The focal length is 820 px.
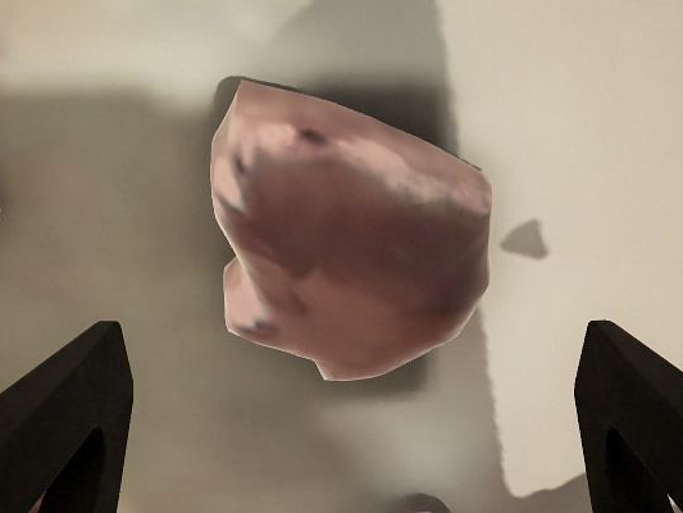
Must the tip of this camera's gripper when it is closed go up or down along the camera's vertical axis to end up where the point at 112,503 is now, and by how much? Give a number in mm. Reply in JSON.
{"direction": "down", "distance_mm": 19}

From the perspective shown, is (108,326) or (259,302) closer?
(108,326)

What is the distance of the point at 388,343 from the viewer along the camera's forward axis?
0.136m

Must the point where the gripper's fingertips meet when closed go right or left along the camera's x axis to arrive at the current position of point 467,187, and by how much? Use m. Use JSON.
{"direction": "right", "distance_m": 0.018}

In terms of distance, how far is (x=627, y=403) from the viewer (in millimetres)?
97

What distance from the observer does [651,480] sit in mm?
103

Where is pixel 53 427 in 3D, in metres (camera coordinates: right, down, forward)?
(-0.032, 0.019, 0.089)

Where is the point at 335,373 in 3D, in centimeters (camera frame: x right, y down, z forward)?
(-0.1, 2.1, 14.5)

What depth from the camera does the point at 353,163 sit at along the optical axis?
0.394ft

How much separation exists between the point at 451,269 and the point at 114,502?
6.0cm

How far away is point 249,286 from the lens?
0.455 ft

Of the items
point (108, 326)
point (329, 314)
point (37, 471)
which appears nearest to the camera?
point (37, 471)

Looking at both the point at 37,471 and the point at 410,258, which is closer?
the point at 37,471

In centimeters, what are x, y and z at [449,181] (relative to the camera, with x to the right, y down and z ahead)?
(1.7, -1.2, 12.6)

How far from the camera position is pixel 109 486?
10.8 centimetres

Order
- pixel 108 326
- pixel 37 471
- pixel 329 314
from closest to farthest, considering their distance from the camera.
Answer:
pixel 37 471
pixel 108 326
pixel 329 314

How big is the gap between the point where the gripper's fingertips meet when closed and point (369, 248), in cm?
1.7

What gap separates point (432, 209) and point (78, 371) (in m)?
0.056

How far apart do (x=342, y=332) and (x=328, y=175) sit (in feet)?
0.096

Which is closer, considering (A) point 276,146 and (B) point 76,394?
(B) point 76,394

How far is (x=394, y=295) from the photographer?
0.424 ft

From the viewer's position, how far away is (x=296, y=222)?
121 mm

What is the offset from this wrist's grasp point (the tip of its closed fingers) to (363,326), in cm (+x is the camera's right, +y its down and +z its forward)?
(0.2, -0.2, 1.7)

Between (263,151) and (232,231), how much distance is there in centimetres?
1.6

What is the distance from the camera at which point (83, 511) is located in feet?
0.335

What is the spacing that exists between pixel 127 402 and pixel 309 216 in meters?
0.038
